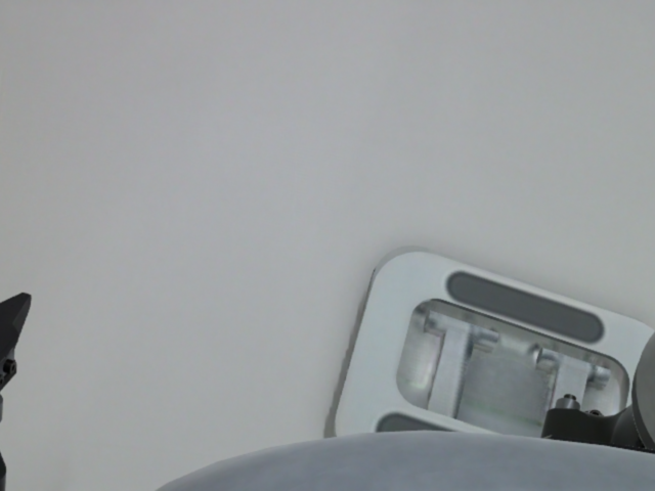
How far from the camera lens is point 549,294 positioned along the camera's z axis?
44.03 inches

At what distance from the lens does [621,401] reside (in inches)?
44.03

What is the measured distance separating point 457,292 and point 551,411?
158mm

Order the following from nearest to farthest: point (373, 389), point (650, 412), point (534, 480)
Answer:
point (534, 480) → point (650, 412) → point (373, 389)

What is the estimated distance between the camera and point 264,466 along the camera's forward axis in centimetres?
41.7

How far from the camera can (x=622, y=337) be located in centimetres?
111.9

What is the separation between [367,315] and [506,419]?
0.080 metres

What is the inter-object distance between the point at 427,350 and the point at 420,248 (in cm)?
5.2

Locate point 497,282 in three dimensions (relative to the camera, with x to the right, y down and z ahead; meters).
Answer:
(0.080, 0.017, 1.114)

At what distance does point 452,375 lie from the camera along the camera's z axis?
1094 mm

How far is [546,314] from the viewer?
111.4 cm

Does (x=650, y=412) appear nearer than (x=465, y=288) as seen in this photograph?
Yes

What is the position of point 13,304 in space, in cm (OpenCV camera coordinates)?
(-12.3, 2.3, 93.5)

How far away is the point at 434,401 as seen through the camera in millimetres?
1087

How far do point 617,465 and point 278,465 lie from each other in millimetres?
60

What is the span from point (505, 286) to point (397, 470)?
2.323ft

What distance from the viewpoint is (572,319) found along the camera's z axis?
3.662 feet

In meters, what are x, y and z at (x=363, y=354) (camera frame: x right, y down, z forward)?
(0.016, 0.049, 1.082)

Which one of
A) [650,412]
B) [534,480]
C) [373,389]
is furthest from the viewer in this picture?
[373,389]

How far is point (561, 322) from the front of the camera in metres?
1.114

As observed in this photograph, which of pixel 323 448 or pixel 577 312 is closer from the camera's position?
pixel 323 448

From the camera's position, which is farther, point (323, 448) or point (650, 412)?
point (650, 412)
